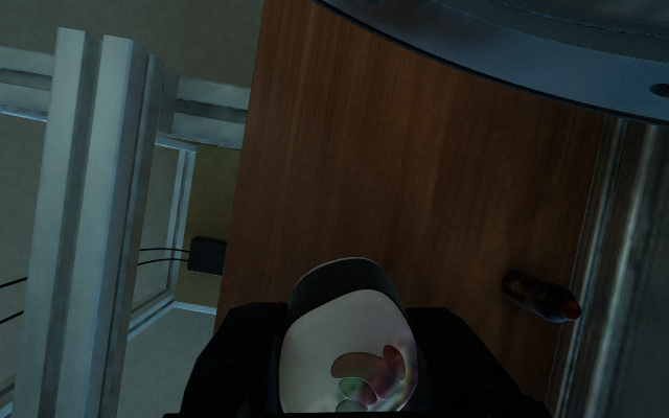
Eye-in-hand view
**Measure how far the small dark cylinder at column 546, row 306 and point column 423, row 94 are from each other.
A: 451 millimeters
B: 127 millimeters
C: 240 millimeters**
B: 127 millimeters

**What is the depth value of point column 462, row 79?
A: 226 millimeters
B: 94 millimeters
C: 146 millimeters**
A: 226 millimeters

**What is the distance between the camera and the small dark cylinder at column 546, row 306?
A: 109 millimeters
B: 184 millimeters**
B: 184 millimeters

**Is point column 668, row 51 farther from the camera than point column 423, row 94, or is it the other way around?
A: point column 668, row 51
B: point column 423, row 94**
B: point column 423, row 94

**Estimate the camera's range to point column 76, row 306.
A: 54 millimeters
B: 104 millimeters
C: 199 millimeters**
C: 199 millimeters

